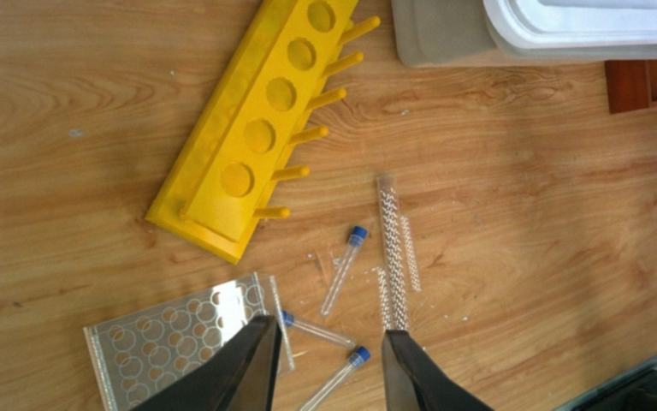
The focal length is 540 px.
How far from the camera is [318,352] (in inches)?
18.41

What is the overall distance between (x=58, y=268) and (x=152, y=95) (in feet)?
0.455

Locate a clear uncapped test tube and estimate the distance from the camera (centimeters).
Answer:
(383, 306), 49.1 centimeters

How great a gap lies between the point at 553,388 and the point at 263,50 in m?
0.498

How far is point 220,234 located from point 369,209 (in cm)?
19.7

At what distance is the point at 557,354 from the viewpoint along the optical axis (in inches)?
24.84

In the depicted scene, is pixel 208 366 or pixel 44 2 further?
pixel 44 2

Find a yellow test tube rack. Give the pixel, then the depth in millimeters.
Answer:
[297, 61], 446 millimeters

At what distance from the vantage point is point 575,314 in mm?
649

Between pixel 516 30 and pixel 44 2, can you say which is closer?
pixel 516 30

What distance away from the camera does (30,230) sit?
1.172ft

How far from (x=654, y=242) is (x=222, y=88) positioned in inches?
24.97

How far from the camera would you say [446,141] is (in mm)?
549

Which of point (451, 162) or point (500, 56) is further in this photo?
point (451, 162)

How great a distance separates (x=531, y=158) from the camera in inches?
24.22

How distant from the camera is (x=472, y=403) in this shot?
0.091 meters

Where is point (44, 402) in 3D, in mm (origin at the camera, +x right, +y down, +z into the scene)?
(-188, 130, 360)

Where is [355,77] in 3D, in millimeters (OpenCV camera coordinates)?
(25, -117, 493)

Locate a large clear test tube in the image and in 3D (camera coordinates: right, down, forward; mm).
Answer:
(400, 292), at (66, 79, 492)

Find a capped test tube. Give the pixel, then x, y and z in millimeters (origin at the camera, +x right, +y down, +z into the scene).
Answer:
(336, 377), at (7, 147, 464)

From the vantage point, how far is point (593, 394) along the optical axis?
2.184ft
